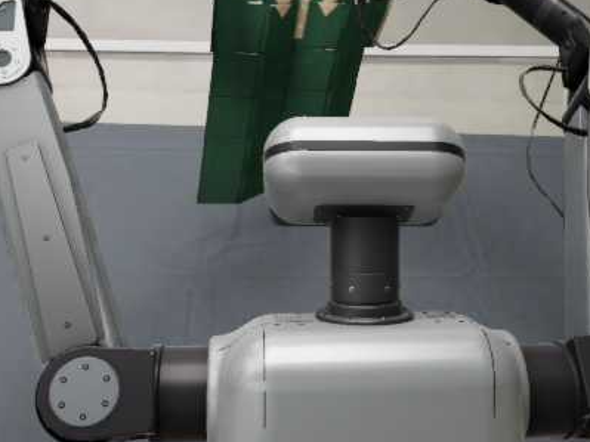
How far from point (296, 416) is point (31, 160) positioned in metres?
0.354

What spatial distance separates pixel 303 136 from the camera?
652mm

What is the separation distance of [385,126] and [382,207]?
0.241ft

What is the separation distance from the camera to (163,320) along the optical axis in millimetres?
1329

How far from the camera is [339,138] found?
65.2 centimetres

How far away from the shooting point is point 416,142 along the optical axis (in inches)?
25.68

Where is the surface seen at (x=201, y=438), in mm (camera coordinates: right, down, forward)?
(-84, 196, 686)

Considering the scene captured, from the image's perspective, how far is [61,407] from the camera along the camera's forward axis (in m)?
0.651

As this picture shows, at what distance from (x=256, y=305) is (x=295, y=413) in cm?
74.4

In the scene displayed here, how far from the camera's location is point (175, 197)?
61.03 inches

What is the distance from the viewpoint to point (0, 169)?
0.734 meters

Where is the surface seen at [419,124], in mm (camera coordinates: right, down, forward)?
(110, -85, 663)

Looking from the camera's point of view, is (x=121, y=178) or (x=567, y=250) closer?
(x=567, y=250)

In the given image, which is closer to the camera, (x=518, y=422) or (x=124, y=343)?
(x=518, y=422)

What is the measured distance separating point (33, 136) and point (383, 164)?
1.140 feet

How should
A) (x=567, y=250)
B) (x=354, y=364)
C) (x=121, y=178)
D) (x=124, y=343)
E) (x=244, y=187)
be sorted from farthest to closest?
(x=121, y=178) > (x=244, y=187) > (x=567, y=250) > (x=124, y=343) > (x=354, y=364)

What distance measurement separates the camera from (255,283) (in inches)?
54.90

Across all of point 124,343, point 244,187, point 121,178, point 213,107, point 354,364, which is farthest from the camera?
point 121,178

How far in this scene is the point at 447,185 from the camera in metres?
0.657

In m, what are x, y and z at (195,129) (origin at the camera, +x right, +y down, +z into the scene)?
(-0.223, -0.207, 1.710)

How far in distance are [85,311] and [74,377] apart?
0.063 meters

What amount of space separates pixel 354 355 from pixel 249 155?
2.576 ft

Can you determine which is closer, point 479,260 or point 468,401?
point 468,401
